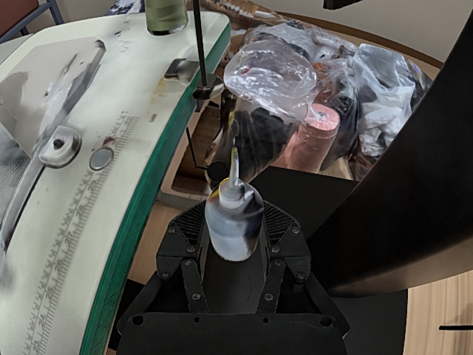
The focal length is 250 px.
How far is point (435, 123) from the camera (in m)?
0.162
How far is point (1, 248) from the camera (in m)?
0.149
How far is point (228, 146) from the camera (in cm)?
41.9
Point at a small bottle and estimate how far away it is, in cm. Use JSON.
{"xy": [226, 204], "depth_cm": 14.2}
